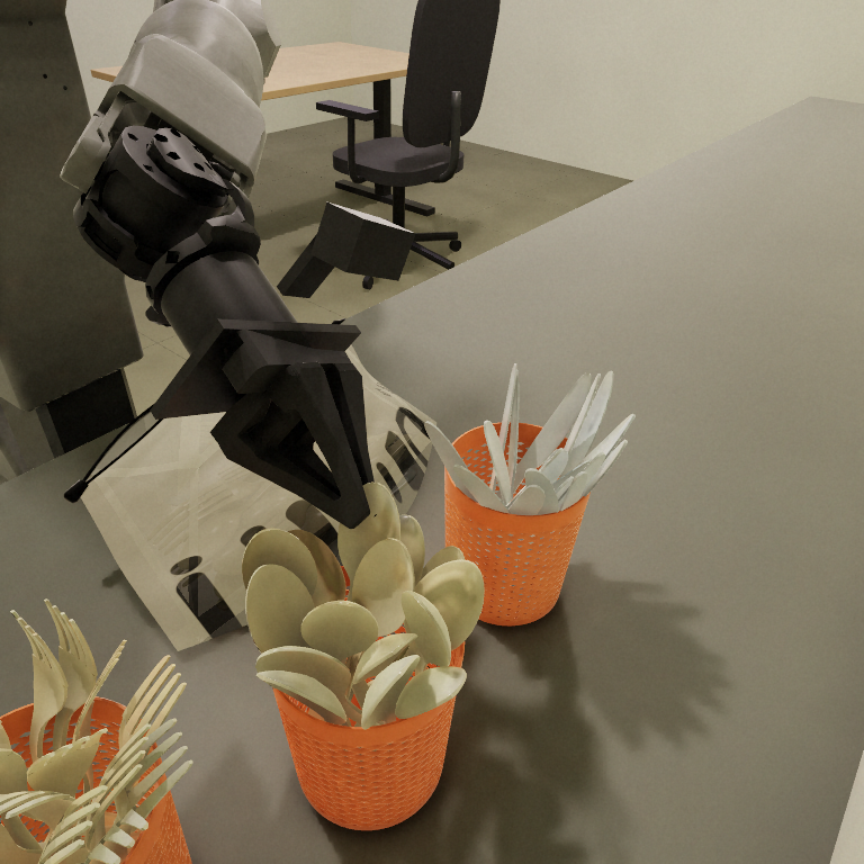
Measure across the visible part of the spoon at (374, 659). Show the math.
Physical size ≈ 3.0 cm
Opposite edges: (352, 682), (402, 633)
Apparent size = sqrt((402 - 352)^2 + (682 - 633)^2) = 70 px
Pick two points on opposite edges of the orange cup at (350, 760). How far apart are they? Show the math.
Physical size ≈ 7.7 cm
Opposite edges: (292, 757), (443, 765)
Apparent size = sqrt((443 - 292)^2 + (765 - 757)^2) = 151 px
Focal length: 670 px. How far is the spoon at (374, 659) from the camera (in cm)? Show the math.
Depth = focal length * physical size / apparent size = 670 * 3.0 / 70 = 28.7 cm
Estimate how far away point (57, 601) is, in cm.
45.6
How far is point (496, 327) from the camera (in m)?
0.79
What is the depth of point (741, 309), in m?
0.85
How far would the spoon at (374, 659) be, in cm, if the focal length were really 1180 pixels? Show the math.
Depth = focal length * physical size / apparent size = 1180 * 3.0 / 70 = 50.6 cm
